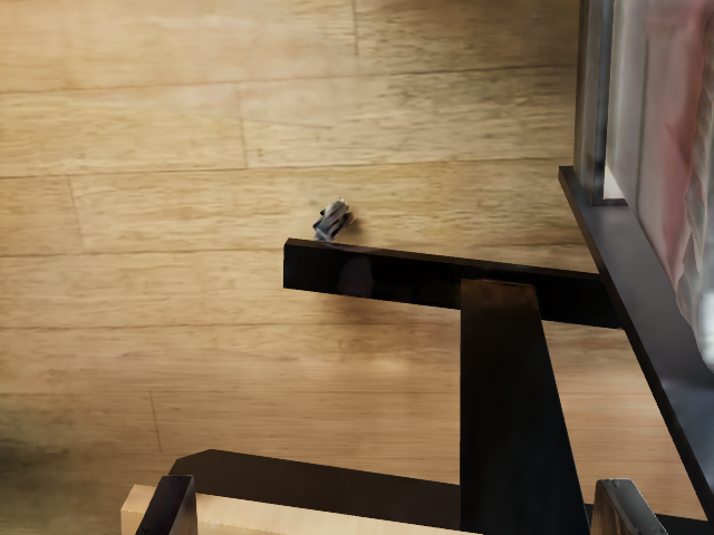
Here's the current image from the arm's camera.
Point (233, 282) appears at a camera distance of 131.0 cm.
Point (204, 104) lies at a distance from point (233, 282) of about 29.7 cm.
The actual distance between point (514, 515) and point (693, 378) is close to 18.6 cm.
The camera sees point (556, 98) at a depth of 114.1 cm.
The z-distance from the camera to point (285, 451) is 142.5 cm.
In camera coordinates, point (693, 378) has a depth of 54.5 cm.
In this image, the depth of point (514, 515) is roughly 63.5 cm.
